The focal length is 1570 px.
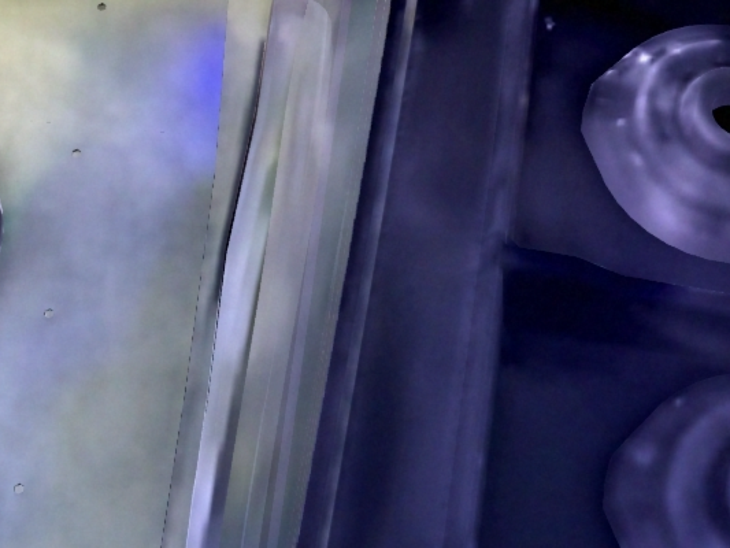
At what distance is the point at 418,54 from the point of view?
227 mm

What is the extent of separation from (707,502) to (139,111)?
0.22m

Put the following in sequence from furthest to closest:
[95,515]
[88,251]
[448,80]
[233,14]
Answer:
[233,14], [88,251], [95,515], [448,80]

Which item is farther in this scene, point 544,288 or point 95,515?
point 95,515

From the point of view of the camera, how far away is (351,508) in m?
0.19

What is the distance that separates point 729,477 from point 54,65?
0.768ft

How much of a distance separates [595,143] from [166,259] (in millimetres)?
156

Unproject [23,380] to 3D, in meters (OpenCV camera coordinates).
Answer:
(-0.076, 0.024, 0.352)

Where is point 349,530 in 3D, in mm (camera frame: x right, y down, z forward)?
(-2, 31, 192)

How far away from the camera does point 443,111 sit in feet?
0.73

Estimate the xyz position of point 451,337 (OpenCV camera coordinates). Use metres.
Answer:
(0.011, 0.008, 0.205)

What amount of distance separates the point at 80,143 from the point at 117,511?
3.59 inches

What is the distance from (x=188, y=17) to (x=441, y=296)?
0.665ft

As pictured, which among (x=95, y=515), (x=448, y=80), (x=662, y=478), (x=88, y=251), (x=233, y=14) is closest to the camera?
(x=662, y=478)

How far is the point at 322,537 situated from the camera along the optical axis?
0.657 feet

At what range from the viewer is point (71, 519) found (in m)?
0.34

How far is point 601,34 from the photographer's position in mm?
245

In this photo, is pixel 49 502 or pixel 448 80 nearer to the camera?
pixel 448 80

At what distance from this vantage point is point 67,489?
13.49 inches

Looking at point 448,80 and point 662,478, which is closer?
point 662,478

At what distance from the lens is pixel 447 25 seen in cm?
22.9

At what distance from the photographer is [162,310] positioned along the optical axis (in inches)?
14.17

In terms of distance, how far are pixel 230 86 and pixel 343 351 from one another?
0.573ft
